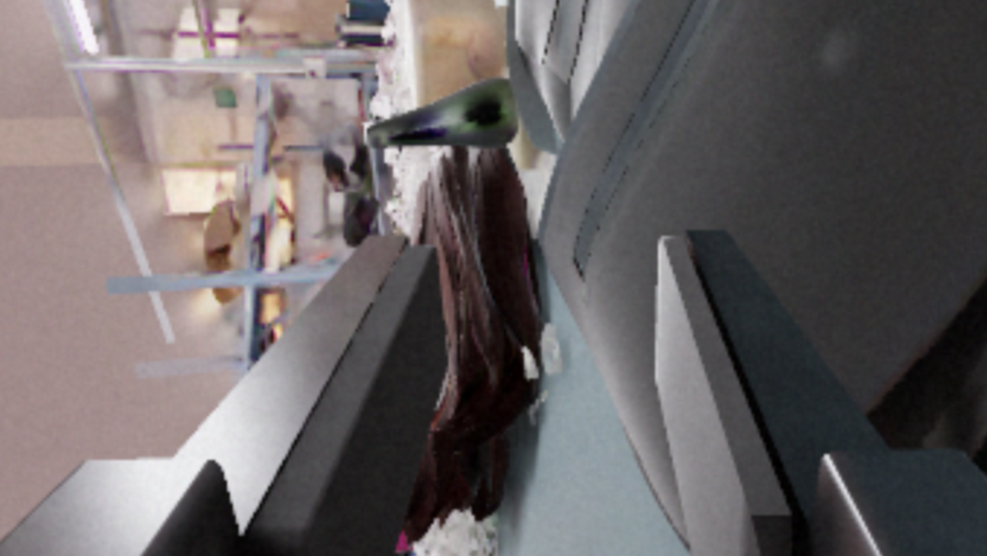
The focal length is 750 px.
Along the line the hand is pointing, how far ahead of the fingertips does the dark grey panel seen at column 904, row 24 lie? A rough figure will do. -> 5 inches
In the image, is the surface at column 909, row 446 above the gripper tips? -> no
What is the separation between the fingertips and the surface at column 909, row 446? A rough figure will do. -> 7 inches
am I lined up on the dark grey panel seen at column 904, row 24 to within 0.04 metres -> no
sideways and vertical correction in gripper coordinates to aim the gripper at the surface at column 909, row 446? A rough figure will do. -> 4 inches right, then 4 inches down
